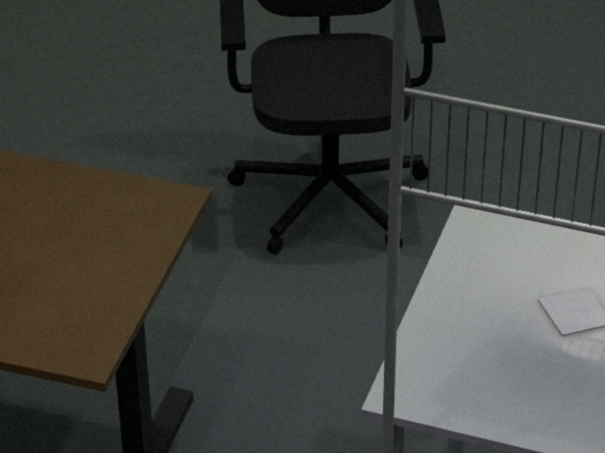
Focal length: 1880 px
Question: Give an estimate of the distance between the white board at (589,312) and the spot at (60,344).
[A] 0.9 feet
[B] 8.6 feet
[C] 2.0 feet
[D] 4.1 feet
Answer: [D] 4.1 feet

Question: does the white board at (589,312) sit closer to the lens than the spot at (575,122) does
[A] Yes
[B] No
Answer: [B] No

Question: Checking: how far is the spot at (60,344) from my camera right now?
[A] 9.8 feet
[B] 6.7 feet
[C] 14.4 feet
[D] 4.6 feet
Answer: [C] 14.4 feet

Question: Tell me the distance between the camera and the spot at (309,130).
[A] 27.3 feet
[B] 18.1 feet
Answer: [B] 18.1 feet

